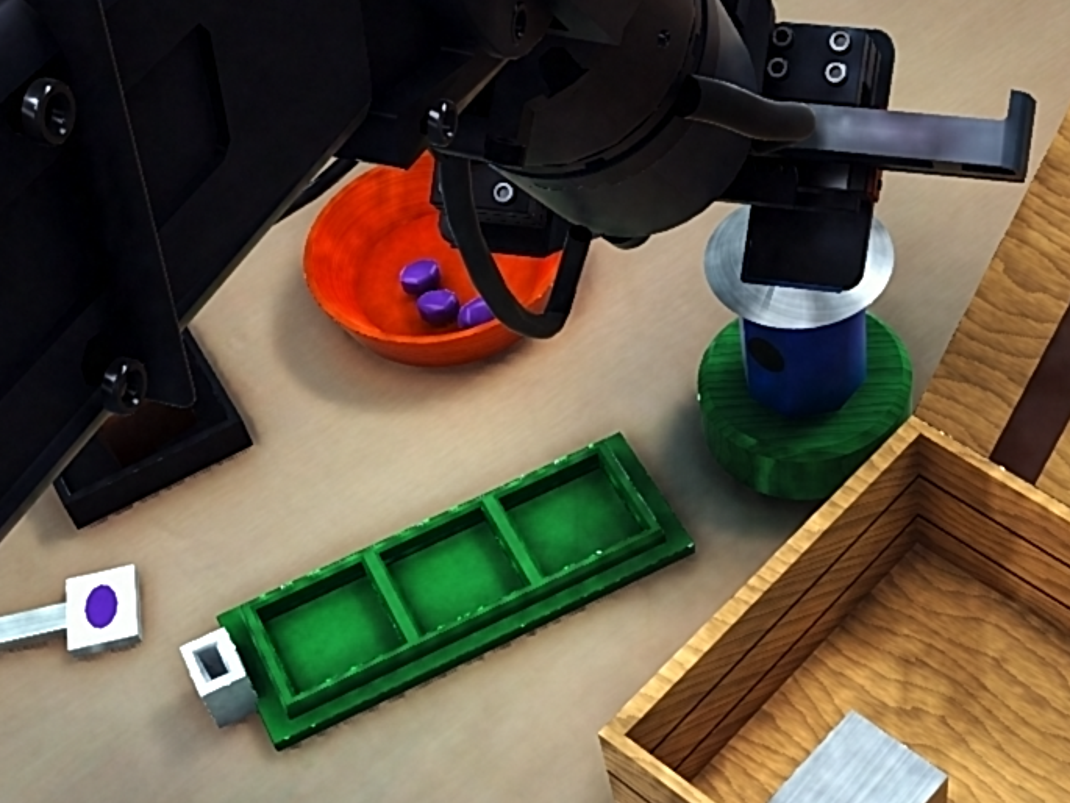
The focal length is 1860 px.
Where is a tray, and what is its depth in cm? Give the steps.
Position in the image: (486, 597)
Opposite edges: (204, 704), (657, 488)
Apparent size = sqrt((657 - 204)^2 + (704 - 488)^2) = 502 px
Actual size: about 15.7 cm
Distance from the camera = focal length * actual size / apparent size = 1860 * 15.7 / 502 = 58.2 cm
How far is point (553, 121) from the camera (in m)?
0.316
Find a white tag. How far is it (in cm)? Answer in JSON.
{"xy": [102, 622], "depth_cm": 59.2}
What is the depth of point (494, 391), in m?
0.644
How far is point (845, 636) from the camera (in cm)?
56.6
